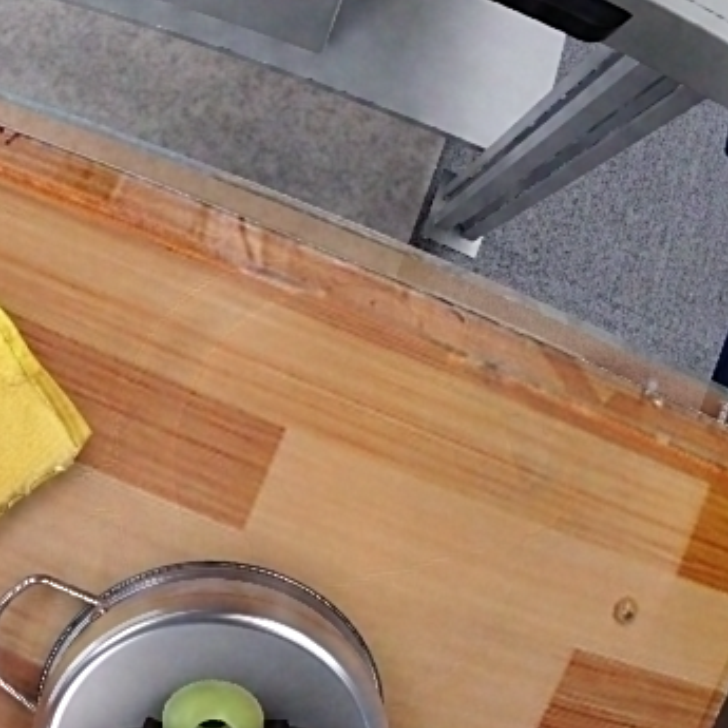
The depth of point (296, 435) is 22.4 cm.
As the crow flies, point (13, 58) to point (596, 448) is 71.1 cm.
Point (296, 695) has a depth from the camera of 19.0 cm.
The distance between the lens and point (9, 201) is 21.1 cm.
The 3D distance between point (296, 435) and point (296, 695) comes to 7.1 cm.
